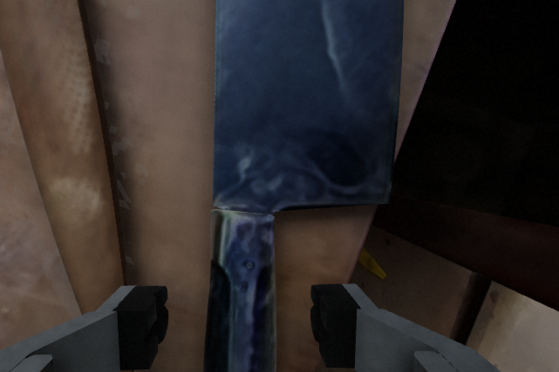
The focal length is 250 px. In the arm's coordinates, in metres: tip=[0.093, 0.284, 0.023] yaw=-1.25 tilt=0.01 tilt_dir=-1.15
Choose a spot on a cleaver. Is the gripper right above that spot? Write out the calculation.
Cleaver: pixel (297, 107)
Spot straight below the gripper: (239, 292)
Offset right in the image ≈ 0.024 m
Offset up in the image ≈ 0.072 m
Image right, in the arm's axes = (cos(yaw), sin(yaw)) = (cos(-1.25), sin(-1.25)) = (0.315, -0.949)
Image up, in the arm's axes = (-sin(yaw), cos(yaw)) = (0.949, 0.315)
Move = offset right × image right + offset up × image up = 0.024 × (0.315, -0.949) + 0.072 × (0.949, 0.315) = (0.076, 0.000) m
Goal = tip + move = (0.093, 0.284) + (0.076, 0.000) = (0.169, 0.284) m
Length of the move = √(0.076² + 0.000²) = 0.076 m
Lined up (within 0.02 m)? 0.076 ≥ 0.02, so no
